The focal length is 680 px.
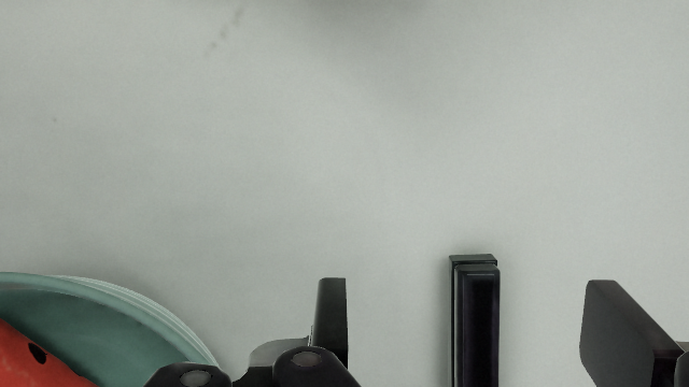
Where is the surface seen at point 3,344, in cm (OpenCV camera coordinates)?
(-12.5, 5.6, 25.2)

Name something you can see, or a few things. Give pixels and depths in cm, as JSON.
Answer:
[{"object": "small black block", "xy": [475, 312], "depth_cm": 28.9}]

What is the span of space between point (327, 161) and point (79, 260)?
0.12 metres

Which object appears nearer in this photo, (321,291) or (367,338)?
(321,291)

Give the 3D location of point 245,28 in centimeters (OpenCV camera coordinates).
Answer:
(-4.1, -6.8, 28.4)

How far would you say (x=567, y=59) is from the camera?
29.0 cm

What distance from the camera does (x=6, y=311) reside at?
28.0 cm

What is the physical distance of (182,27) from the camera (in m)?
0.28

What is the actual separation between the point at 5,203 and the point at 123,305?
11.8cm

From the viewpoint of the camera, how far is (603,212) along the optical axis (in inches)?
11.95

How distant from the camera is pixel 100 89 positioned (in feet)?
0.94

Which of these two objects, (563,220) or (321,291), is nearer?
(321,291)

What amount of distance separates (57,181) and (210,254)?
0.07 m

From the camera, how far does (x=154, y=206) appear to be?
0.30 meters

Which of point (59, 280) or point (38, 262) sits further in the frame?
point (38, 262)

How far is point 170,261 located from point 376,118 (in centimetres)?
11.0

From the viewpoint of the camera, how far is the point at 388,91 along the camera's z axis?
0.29m

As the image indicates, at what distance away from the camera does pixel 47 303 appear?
28.4 centimetres
